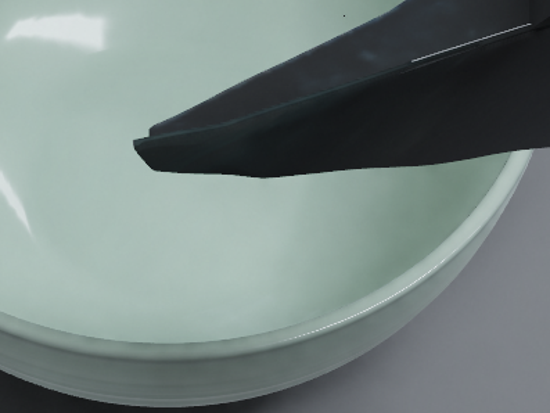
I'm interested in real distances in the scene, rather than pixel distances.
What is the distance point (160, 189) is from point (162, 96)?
0.021m

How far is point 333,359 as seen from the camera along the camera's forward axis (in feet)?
1.933

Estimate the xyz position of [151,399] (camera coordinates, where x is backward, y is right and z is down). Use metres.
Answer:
(-0.591, -0.021, 0.033)

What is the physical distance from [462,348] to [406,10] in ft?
0.620

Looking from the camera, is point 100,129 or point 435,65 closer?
point 435,65

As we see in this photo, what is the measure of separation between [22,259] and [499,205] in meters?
0.098

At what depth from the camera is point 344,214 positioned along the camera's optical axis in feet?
2.113

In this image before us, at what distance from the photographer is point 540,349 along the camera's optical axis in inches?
25.13

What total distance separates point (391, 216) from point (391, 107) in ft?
0.575

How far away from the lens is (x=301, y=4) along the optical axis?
663 mm

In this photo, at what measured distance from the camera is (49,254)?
640 millimetres

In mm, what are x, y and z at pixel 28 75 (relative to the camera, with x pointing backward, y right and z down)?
(-658, -46, -25)

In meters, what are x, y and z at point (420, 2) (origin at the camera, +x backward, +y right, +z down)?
(-0.457, 0.019, -0.027)

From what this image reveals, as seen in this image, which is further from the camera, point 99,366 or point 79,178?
point 79,178

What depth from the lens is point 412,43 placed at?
0.456 metres

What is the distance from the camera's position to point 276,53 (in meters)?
0.662

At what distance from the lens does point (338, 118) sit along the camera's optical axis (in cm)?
46.4

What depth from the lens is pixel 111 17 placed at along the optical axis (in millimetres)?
665

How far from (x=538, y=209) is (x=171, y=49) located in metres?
0.076

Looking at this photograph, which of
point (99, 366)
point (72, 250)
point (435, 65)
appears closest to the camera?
point (435, 65)

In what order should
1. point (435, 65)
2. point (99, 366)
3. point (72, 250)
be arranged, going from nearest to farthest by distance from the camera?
point (435, 65)
point (99, 366)
point (72, 250)

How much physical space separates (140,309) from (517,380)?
70 millimetres

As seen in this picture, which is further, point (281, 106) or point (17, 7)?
point (17, 7)
